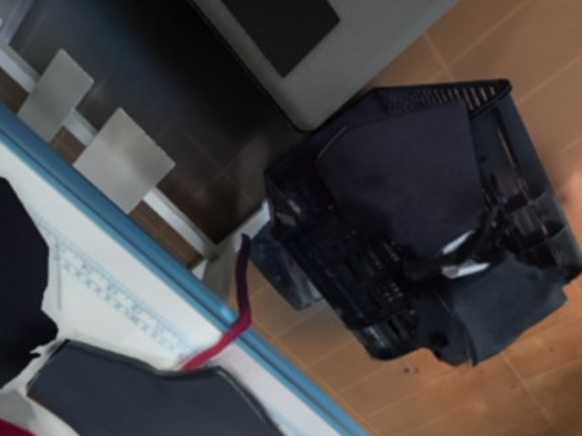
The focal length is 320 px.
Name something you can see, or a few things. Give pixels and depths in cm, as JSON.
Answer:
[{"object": "dark cloth", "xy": [461, 289], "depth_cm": 51.3}]

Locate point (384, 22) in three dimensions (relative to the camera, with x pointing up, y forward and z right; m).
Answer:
(0.384, 0.729, 0.167)

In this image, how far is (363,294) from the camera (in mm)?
553

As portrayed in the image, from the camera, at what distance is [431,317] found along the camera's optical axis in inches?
21.90

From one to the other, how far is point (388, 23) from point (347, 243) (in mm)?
487

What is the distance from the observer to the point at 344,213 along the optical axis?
0.500 metres

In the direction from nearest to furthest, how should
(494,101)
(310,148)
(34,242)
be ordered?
1. (34,242)
2. (494,101)
3. (310,148)

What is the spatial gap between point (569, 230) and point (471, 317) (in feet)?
0.633

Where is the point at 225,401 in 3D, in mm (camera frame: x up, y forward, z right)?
(-169, 268, -63)

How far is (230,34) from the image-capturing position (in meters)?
0.701

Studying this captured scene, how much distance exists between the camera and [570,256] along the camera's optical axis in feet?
1.850

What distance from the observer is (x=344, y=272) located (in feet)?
1.756

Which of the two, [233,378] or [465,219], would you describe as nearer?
[233,378]

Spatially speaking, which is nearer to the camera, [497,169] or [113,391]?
[113,391]

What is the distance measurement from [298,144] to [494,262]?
1.990ft

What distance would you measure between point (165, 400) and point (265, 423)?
0.320 ft

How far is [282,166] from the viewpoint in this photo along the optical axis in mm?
965

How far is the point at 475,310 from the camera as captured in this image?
511 mm
